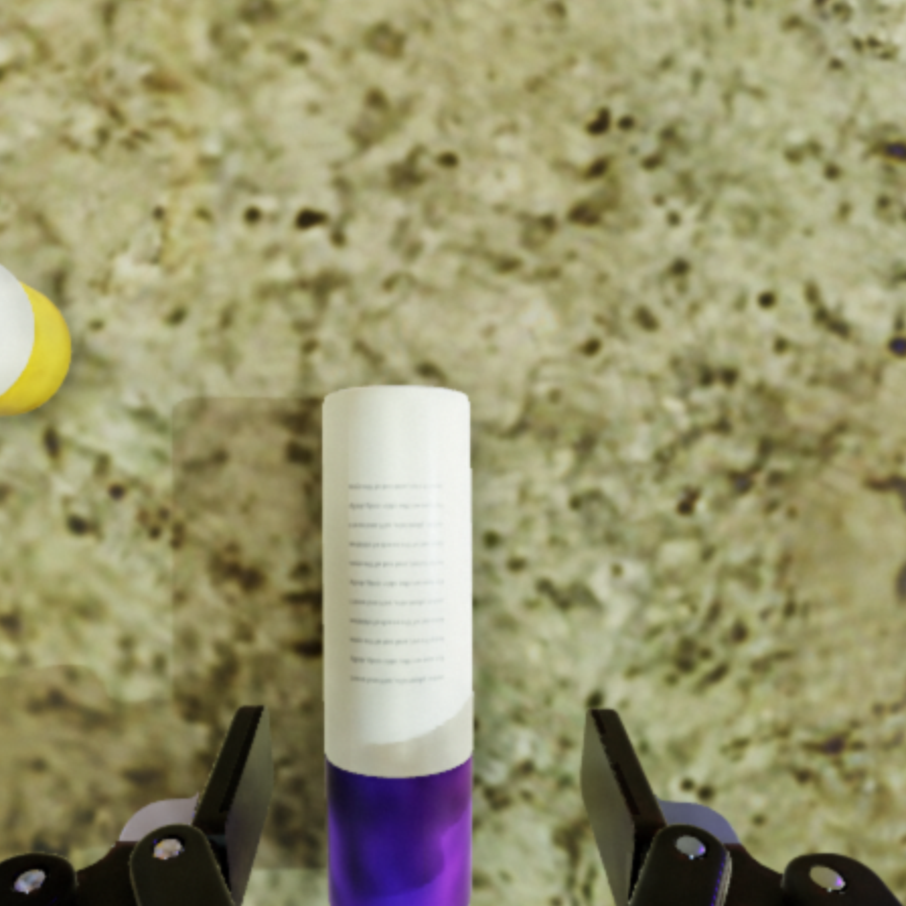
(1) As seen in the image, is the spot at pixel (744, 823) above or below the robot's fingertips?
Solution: below
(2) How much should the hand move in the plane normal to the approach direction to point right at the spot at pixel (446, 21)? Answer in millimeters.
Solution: 6 mm right / 161 mm up
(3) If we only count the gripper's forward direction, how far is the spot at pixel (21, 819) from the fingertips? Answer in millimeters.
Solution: approximately 13 mm
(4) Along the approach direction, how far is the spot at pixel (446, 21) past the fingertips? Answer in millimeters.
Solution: approximately 76 mm
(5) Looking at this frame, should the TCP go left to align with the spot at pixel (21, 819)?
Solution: yes
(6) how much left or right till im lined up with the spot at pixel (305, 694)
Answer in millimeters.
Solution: 31 mm left
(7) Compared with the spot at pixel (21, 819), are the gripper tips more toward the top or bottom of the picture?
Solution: top
